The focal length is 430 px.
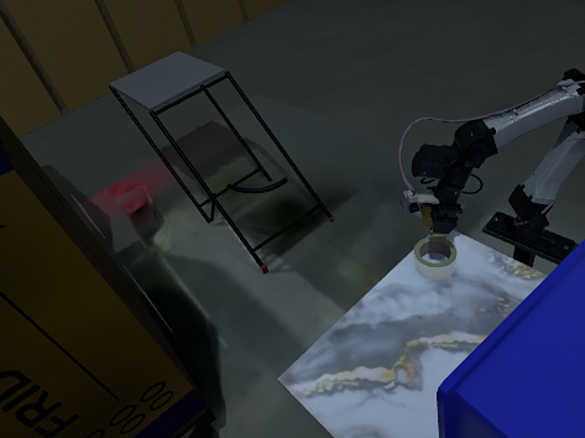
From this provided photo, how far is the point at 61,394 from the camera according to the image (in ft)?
3.680

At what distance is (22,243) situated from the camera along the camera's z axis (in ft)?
2.942

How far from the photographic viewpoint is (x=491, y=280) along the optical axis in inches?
41.78

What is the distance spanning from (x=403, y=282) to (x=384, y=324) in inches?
5.22

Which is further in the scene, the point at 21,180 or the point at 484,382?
the point at 21,180

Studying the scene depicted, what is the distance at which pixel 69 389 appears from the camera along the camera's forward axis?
1.132 meters

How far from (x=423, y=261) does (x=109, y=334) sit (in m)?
0.821

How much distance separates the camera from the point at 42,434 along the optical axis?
3.746 feet

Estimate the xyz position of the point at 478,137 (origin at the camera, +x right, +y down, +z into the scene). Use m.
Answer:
(0.379, -0.166, 0.871)

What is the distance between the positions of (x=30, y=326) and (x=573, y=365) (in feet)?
3.391

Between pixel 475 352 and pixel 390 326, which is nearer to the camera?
pixel 475 352

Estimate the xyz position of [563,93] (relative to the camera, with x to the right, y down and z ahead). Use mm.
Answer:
(531, -246, 830)

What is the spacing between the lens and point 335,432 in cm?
88.7

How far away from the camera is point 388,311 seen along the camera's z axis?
105.9 centimetres

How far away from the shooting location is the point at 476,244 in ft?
3.765

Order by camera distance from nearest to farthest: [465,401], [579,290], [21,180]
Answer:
[465,401]
[579,290]
[21,180]

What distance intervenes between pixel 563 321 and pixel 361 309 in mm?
562

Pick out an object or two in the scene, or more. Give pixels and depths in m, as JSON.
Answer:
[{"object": "red grey container", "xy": [145, 225], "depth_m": 2.323}]
